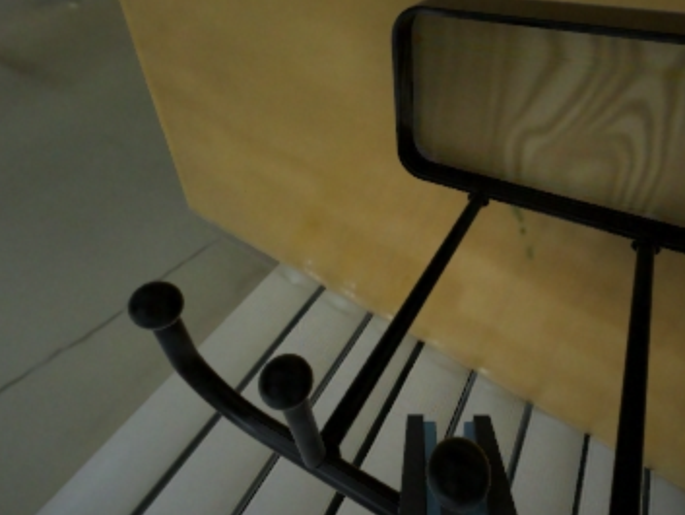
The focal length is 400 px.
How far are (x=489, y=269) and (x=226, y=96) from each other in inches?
12.43

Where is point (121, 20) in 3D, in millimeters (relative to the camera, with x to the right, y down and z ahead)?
(-555, -624, 1097)

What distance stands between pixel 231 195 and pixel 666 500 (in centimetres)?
64.5

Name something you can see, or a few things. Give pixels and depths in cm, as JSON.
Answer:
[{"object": "black jewelry stand", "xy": [583, 94], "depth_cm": 16.3}]

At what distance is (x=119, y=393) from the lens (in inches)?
22.96

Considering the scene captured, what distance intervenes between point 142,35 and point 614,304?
1.706 ft

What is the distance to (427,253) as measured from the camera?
403mm

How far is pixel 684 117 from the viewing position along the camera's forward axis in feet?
0.474

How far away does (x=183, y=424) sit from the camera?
475mm

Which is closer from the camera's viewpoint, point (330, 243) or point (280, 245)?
point (330, 243)

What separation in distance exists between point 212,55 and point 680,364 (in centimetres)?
50.9

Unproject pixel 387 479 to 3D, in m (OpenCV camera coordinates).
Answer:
(0.055, 0.231, 0.443)

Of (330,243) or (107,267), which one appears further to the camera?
(107,267)

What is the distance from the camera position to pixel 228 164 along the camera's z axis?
0.503 meters

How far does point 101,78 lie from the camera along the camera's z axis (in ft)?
3.116

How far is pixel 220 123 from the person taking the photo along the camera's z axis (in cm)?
45.4

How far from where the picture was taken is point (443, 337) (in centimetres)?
49.6
